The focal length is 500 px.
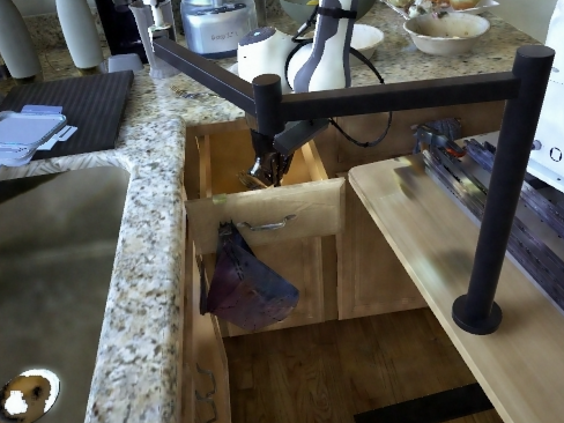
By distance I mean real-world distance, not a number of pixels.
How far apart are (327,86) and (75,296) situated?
66.1cm

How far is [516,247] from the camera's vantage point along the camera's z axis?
707mm

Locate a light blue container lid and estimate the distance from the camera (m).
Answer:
(49, 120), 1.089 m

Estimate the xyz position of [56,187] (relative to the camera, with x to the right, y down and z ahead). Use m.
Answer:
(-0.472, -0.050, 1.035)

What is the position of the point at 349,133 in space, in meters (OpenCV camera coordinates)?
(0.163, -0.189, 1.217)

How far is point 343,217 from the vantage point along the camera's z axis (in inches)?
40.08

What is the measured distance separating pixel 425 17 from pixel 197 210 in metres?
0.84

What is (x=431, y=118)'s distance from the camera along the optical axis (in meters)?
1.22

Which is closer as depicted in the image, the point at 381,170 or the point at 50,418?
the point at 50,418

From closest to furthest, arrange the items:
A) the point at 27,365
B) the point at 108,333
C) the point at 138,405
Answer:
the point at 138,405, the point at 108,333, the point at 27,365

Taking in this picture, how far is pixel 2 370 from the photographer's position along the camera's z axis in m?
0.89

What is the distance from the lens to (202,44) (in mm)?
1324

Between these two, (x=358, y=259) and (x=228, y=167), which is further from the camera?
(x=358, y=259)

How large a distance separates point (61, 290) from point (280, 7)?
1108mm

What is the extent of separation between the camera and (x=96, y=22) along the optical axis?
156.7 cm

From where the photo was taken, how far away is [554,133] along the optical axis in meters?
0.80

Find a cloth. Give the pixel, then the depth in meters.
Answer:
[234,290], 1.043 meters

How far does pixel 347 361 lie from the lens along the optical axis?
5.393 ft

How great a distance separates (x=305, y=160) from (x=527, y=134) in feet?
2.54
